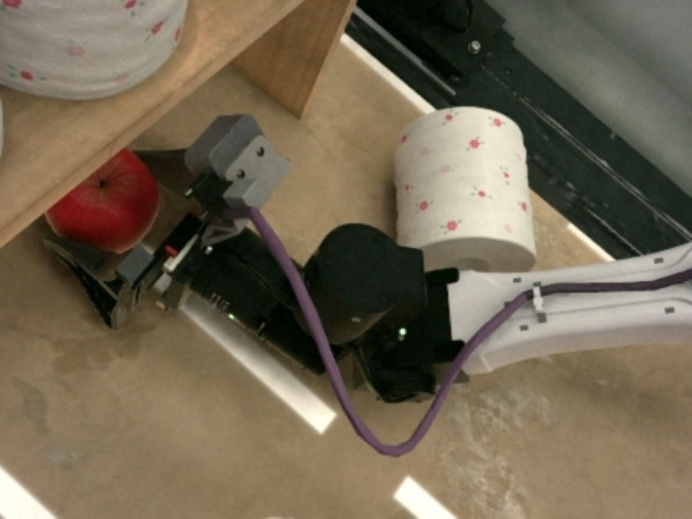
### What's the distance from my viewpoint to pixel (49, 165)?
0.301 metres

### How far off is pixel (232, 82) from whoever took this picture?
0.615 metres

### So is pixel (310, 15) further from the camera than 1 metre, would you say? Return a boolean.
false

